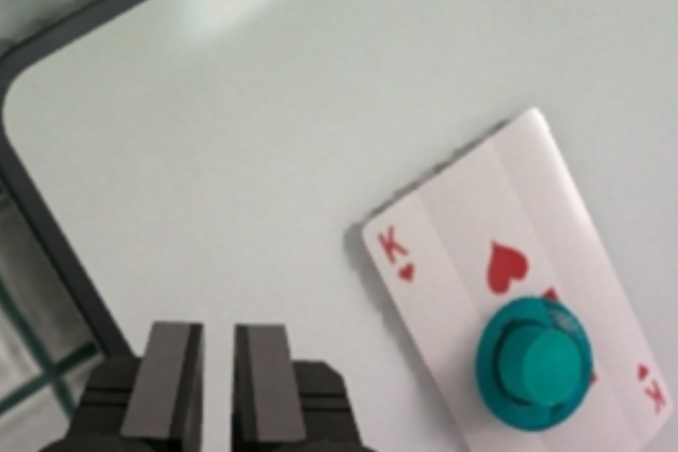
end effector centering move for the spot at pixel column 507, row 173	64 mm to the right, 5 mm up
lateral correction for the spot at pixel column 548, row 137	right
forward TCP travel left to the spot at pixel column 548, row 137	121 mm
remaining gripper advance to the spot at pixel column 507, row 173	113 mm
